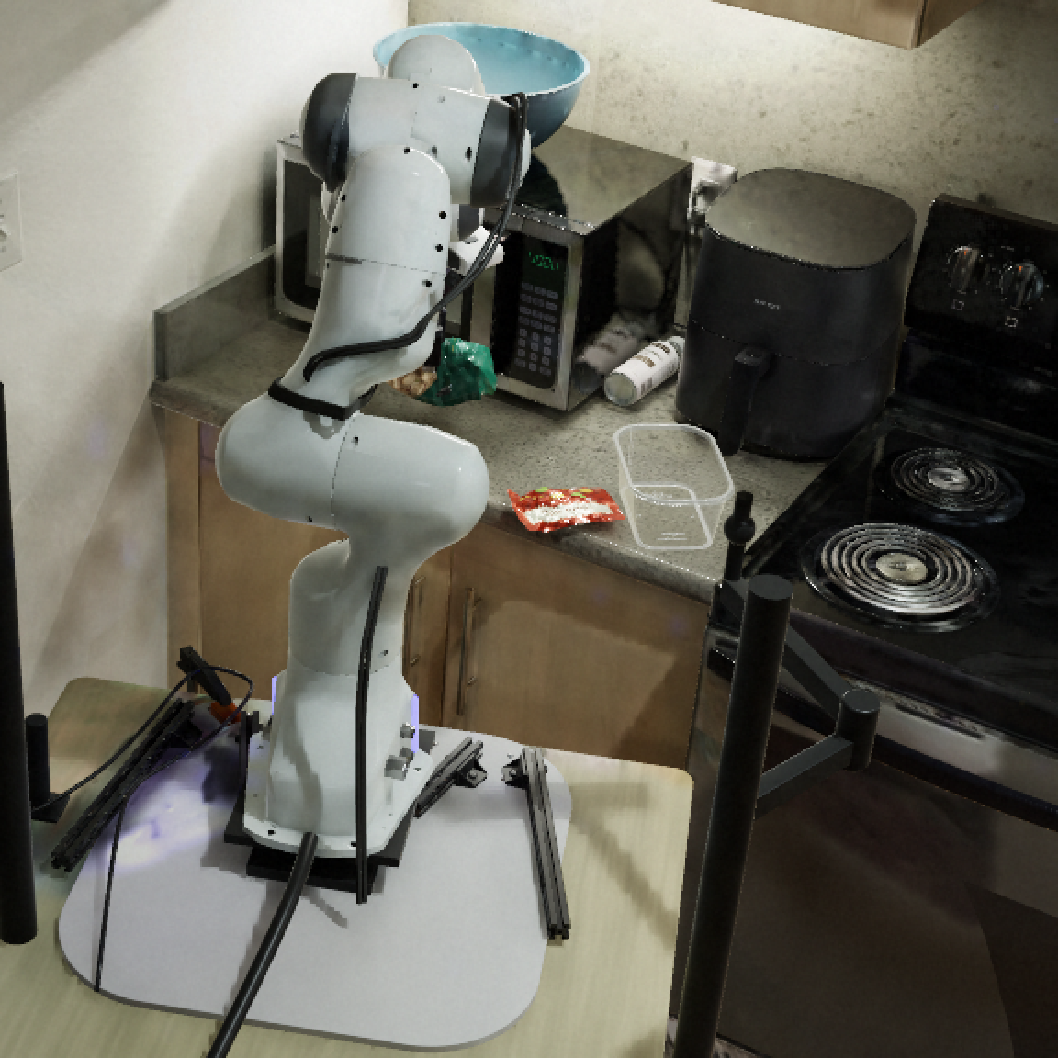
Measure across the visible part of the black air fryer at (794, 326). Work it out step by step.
Physical size: about 39.3 cm
Edge pixels: (771, 458), (821, 174)
Apparent size = sqrt((821 - 771)^2 + (458 - 174)^2) = 288 px
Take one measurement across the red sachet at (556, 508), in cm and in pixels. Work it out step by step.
Physical size: about 12.9 cm
Edge pixels: (514, 511), (617, 505)
Apparent size = sqrt((617 - 514)^2 + (511 - 505)^2) = 103 px
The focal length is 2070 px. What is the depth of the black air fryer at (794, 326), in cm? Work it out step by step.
Depth = focal length * physical size / apparent size = 2070 * 39.3 / 288 = 282.5 cm
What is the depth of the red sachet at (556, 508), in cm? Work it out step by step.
Depth = focal length * physical size / apparent size = 2070 * 12.9 / 103 = 259.3 cm
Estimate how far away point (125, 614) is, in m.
2.907
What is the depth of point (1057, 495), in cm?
263.3
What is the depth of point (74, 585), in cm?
277.0
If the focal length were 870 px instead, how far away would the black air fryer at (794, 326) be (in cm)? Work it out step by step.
Depth = focal length * physical size / apparent size = 870 * 39.3 / 288 = 118.7 cm
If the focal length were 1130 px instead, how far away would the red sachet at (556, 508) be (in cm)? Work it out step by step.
Depth = focal length * physical size / apparent size = 1130 * 12.9 / 103 = 141.5 cm
